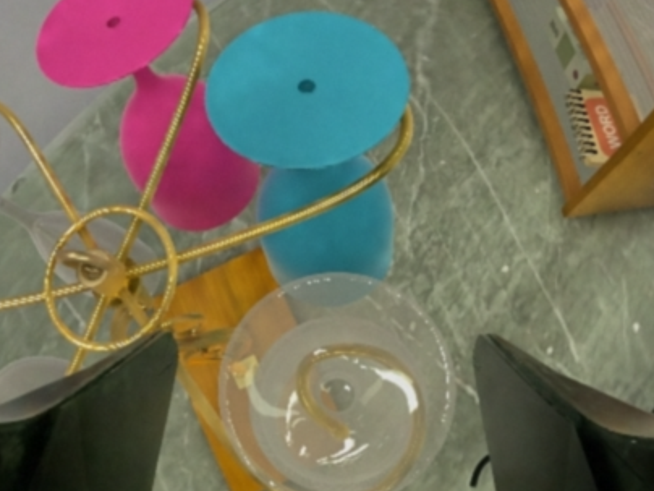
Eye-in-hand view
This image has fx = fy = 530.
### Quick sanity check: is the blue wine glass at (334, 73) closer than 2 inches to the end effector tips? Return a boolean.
False

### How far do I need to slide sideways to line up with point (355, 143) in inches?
Right by 0.3 inches.

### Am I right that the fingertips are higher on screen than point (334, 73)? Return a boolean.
False.

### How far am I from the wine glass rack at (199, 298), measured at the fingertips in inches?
Around 14.6 inches.

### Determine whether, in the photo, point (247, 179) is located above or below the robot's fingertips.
Above.

